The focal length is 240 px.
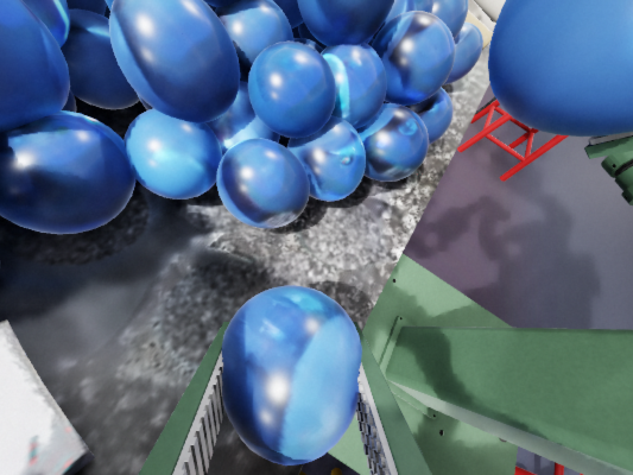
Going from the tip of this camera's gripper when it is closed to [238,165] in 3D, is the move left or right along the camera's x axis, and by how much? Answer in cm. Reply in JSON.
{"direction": "left", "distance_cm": 3.4}

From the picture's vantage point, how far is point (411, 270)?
751mm

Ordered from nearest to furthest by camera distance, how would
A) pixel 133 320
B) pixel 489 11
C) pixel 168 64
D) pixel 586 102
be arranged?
1. pixel 586 102
2. pixel 168 64
3. pixel 133 320
4. pixel 489 11

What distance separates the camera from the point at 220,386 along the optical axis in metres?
0.095

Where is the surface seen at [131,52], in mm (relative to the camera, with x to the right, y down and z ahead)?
(-93, -92, 109)

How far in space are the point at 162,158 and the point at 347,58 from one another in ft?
0.469

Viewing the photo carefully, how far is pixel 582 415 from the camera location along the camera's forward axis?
0.954 feet

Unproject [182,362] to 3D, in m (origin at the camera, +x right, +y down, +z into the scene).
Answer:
(-0.089, 0.082, 0.146)

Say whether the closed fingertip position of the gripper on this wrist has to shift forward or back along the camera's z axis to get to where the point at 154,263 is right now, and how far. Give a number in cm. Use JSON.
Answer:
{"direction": "forward", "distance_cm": 2.7}

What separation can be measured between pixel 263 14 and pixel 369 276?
0.673ft

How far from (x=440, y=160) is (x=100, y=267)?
342 millimetres

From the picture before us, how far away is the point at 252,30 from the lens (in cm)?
15.1

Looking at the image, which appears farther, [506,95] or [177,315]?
[177,315]

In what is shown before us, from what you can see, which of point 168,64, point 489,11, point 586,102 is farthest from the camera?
point 489,11

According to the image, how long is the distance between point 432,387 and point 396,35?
54.3cm

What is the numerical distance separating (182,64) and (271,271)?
0.456 ft

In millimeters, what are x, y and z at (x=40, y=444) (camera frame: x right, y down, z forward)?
(-134, 100, 102)

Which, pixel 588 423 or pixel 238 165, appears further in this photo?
pixel 588 423

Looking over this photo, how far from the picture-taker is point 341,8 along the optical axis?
0.150m

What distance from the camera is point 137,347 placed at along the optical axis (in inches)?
5.55

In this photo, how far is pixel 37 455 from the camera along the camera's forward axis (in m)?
0.100

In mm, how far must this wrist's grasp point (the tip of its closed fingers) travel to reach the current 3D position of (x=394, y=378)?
551

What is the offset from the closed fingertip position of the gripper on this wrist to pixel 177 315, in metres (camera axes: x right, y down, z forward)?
(-0.081, -0.003, 0.021)

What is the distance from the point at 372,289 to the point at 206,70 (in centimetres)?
19.1

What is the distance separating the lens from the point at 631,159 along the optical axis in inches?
14.45

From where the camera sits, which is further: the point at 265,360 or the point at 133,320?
the point at 133,320

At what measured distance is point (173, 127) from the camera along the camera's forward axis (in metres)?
0.138
